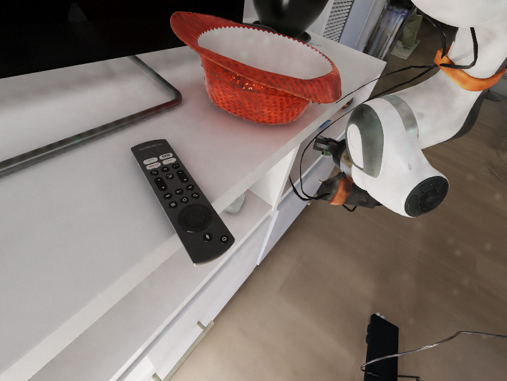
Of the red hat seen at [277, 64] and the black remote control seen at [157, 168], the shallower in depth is the black remote control.
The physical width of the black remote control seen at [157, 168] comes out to 38mm.
